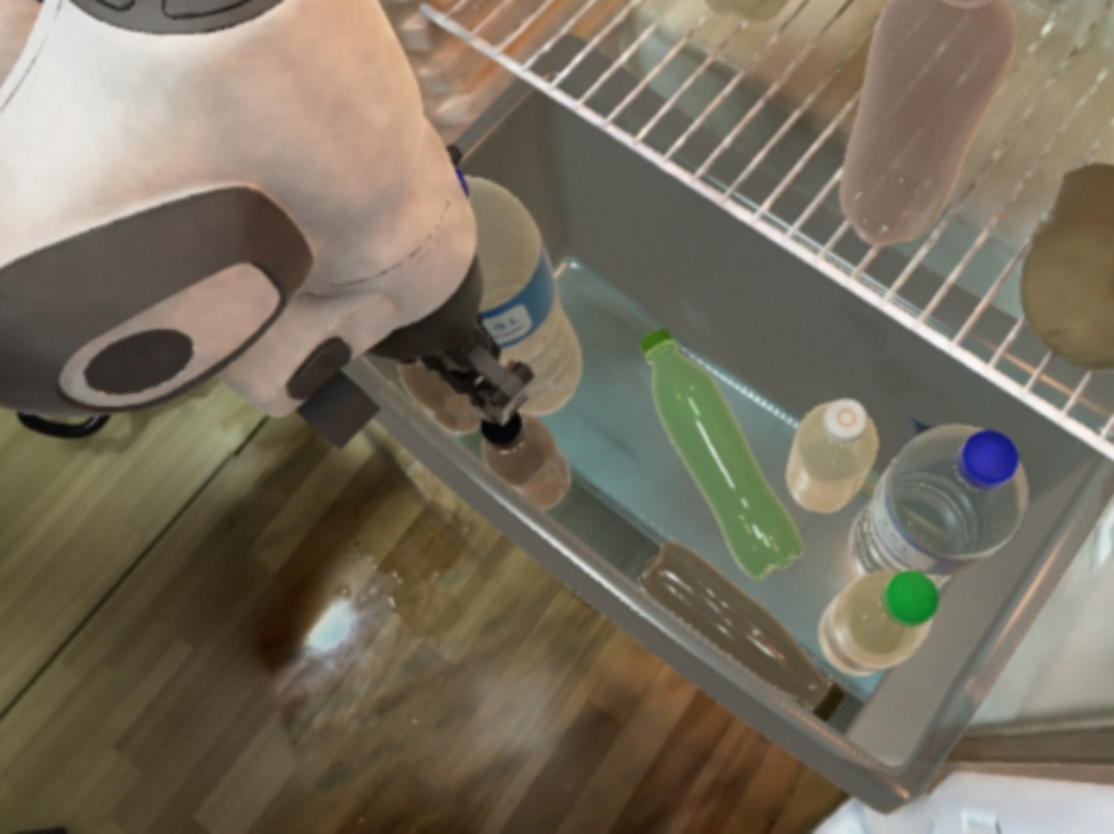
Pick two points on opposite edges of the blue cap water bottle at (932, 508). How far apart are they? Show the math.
Physical size ≈ 8.5 cm
Opposite edges: (879, 481), (1004, 546)
Apparent size = √((1004 − 879)² + (546 − 481)²) = 141 px
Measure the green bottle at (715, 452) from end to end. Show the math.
Physical size ≈ 21.9 cm
Opposite edges: (657, 344), (779, 568)
Apparent size = √((779 − 657)² + (568 − 344)²) = 255 px
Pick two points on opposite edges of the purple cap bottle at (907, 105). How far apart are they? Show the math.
Physical size ≈ 5.4 cm
Opposite edges: (862, 95), (981, 123)
Apparent size = √((981 − 862)² + (123 − 95)²) = 122 px
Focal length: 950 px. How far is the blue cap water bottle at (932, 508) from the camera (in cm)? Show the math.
Depth = focal length × physical size ÷ apparent size = 950 × 8.5 ÷ 141 = 57.3 cm
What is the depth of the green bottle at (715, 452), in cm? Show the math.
Depth = focal length × physical size ÷ apparent size = 950 × 21.9 ÷ 255 = 81.6 cm
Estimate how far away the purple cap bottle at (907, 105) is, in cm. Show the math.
Depth = focal length × physical size ÷ apparent size = 950 × 5.4 ÷ 122 = 42.0 cm
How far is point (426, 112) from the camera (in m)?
0.674
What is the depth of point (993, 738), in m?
0.600
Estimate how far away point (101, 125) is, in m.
0.265
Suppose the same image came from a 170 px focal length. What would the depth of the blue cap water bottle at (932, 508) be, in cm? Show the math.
Depth = focal length × physical size ÷ apparent size = 170 × 8.5 ÷ 141 = 10.2 cm
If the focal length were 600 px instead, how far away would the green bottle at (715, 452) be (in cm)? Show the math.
Depth = focal length × physical size ÷ apparent size = 600 × 21.9 ÷ 255 = 51.5 cm
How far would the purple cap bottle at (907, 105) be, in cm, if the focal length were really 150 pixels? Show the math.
Depth = focal length × physical size ÷ apparent size = 150 × 5.4 ÷ 122 = 6.6 cm
